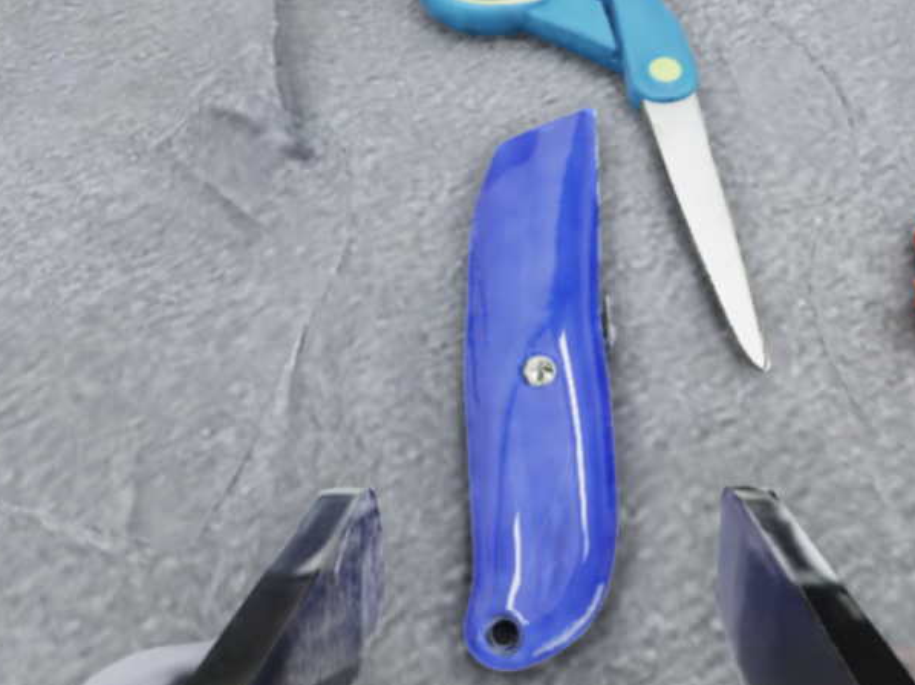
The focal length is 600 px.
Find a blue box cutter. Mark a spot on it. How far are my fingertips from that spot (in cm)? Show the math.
Where the fingertips would meet: pixel (549, 538), depth: about 9.1 cm
Blue box cutter: pixel (565, 456), depth: about 12.7 cm
Ahead = object depth - fingertip depth = 12.7 - 9.1 = 3.6 cm
Right of the fingertips: about 0.4 cm
Down from the fingertips: about -0.3 cm
Total distance = sqrt(ahead^2 + right^2 + down^2) = sqrt(3.6^2 + 0.4^2 + (-0.3)^2) = 3.6 cm
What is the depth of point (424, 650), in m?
0.118
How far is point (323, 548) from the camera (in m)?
0.072
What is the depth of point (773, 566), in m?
0.070
